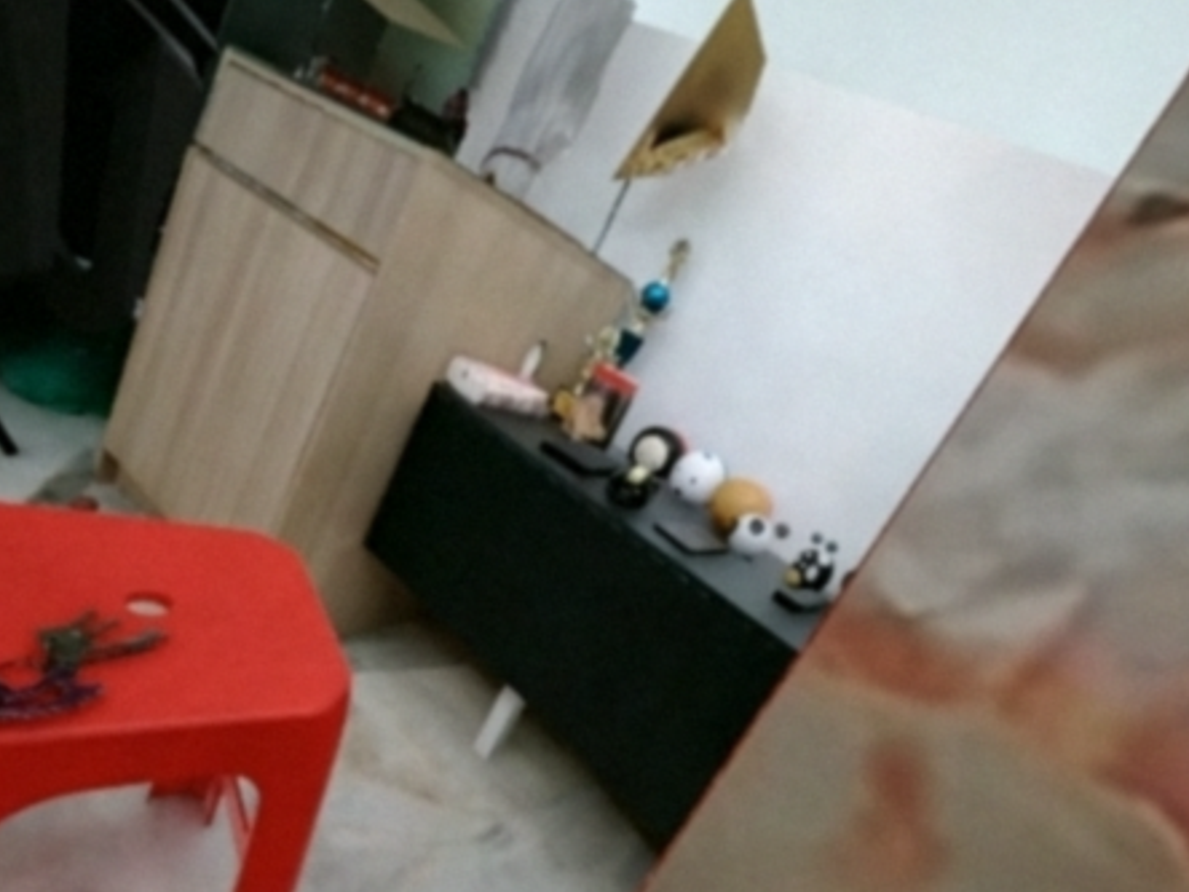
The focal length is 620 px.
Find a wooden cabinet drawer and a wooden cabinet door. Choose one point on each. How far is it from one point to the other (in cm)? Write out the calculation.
Wooden cabinet drawer: at (349, 170), depth ≈ 96.8 cm
Wooden cabinet door: at (226, 381), depth ≈ 109.1 cm
Difference in the image plane ≈ 41.4 cm
Depth difference = 109.1 − 96.8 = 12.3 cm
Straight-line distance = √(difference in the image plane² + depth difference²) = √(41.4² + 12.3²) = 43.2 cm
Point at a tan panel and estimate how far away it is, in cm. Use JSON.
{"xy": [678, 135], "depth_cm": 125.6}
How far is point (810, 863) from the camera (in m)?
0.193
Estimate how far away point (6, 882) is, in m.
0.666
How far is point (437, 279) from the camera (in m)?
0.999
